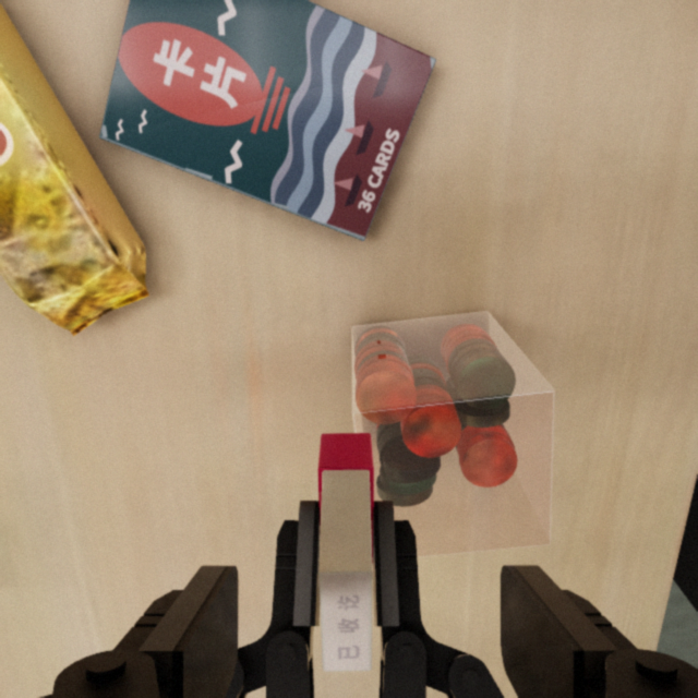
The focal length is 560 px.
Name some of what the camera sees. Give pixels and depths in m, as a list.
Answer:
- clear box [444,467]: 0.241 m

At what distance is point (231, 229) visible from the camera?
1.047ft

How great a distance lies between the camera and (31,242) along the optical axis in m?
0.276

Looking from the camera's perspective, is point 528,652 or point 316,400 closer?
point 528,652

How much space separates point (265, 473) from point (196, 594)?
11.09 inches

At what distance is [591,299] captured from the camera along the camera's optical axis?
334 mm

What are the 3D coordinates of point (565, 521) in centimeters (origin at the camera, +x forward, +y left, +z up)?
(39.1, -15.1, -12.1)

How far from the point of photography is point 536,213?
31.6 centimetres

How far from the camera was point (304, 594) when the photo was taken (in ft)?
0.556

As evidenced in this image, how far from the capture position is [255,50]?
27.1cm

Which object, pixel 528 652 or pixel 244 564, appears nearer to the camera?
pixel 528 652

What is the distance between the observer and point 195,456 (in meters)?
0.372

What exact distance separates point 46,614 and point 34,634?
0.023m

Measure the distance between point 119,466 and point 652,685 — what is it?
362 millimetres

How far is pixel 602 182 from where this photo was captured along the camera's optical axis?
311mm

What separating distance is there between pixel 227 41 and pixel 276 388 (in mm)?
193

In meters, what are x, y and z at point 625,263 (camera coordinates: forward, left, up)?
(0.327, -0.161, 0.050)

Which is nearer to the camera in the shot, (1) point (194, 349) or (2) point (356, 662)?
(2) point (356, 662)
